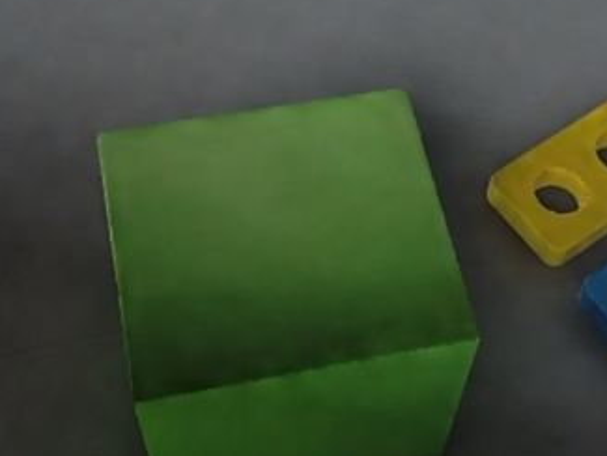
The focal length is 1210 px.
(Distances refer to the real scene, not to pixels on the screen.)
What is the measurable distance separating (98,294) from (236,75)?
6.9 centimetres

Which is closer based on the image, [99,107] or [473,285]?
[473,285]

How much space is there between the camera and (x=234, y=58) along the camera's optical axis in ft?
1.024

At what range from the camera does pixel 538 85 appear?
31.0 cm

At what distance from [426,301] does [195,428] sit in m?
0.046

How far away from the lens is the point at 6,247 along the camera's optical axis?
28.4cm

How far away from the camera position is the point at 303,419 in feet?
0.723

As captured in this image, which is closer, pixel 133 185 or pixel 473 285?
pixel 133 185

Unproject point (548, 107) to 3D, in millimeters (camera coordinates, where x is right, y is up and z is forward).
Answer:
(62, 31, 306)

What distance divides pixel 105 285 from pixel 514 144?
4.15 inches

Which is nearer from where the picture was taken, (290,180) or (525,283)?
(290,180)

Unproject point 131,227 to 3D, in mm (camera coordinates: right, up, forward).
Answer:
(-30, 0, 215)

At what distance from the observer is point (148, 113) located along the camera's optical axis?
0.303 m

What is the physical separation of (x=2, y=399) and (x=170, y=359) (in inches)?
3.03

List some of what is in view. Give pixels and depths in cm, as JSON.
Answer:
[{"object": "green cube", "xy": [221, 270], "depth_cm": 21.1}]

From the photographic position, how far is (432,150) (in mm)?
299

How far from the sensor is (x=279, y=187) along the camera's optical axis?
0.220 metres

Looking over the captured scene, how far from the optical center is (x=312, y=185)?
22.0 cm
